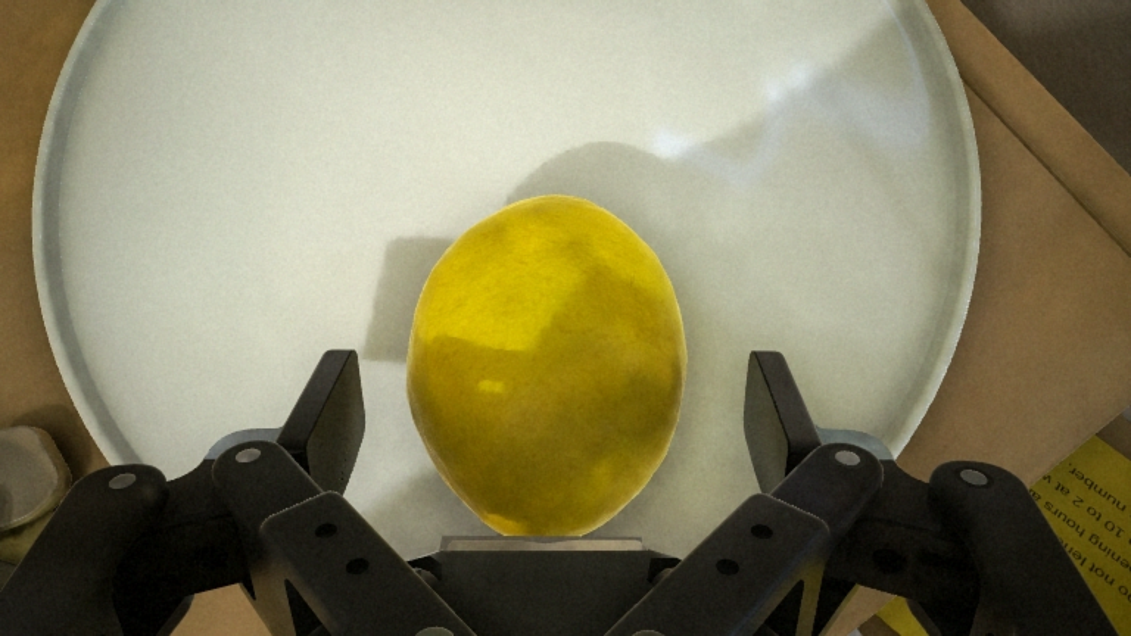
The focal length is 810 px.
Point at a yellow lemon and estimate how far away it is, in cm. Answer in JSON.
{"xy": [514, 343], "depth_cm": 16.1}
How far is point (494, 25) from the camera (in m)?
0.250
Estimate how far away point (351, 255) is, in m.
0.231
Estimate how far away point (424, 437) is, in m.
0.176
